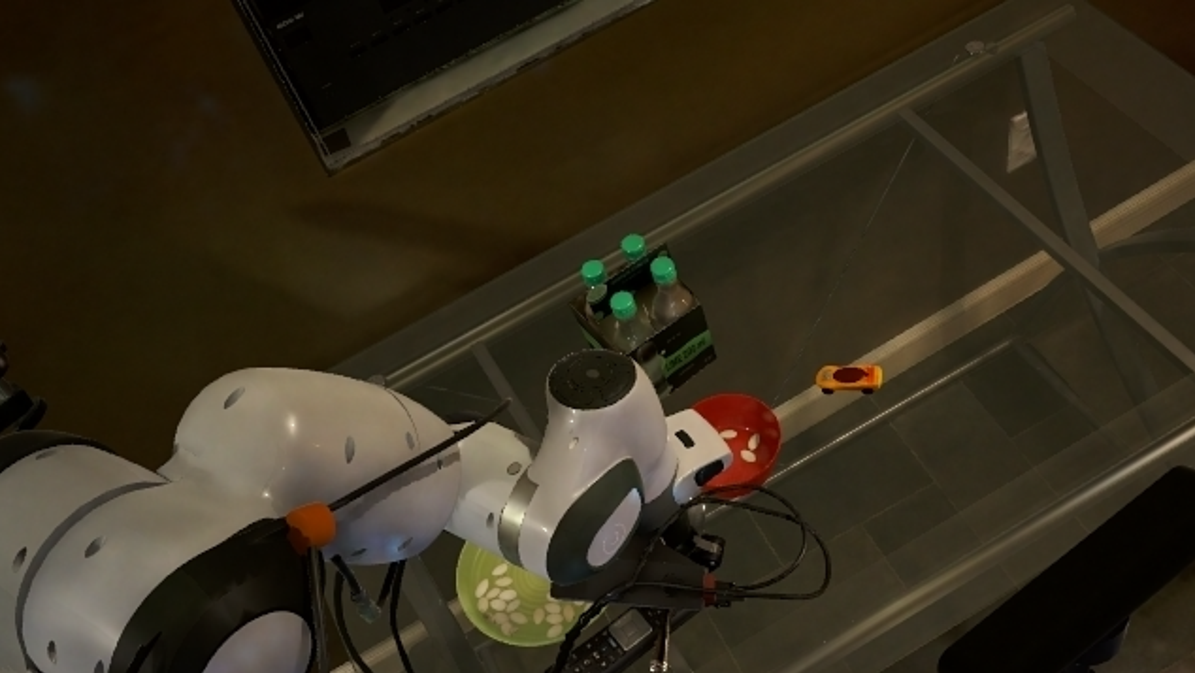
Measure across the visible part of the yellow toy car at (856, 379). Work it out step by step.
Actual size ≈ 7.3 cm
Endpoints: (816, 379), (882, 379)
Size in pixels = 882 - 816 = 66 px
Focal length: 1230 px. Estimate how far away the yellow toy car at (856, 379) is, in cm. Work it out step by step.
Depth = focal length · actual size / size in pixels = 1230 · 7.3 / 66 = 136.0 cm
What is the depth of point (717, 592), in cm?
100.7
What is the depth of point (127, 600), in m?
0.562
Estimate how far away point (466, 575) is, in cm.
133.4
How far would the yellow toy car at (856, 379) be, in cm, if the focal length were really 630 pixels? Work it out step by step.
Depth = focal length · actual size / size in pixels = 630 · 7.3 / 66 = 69.7 cm
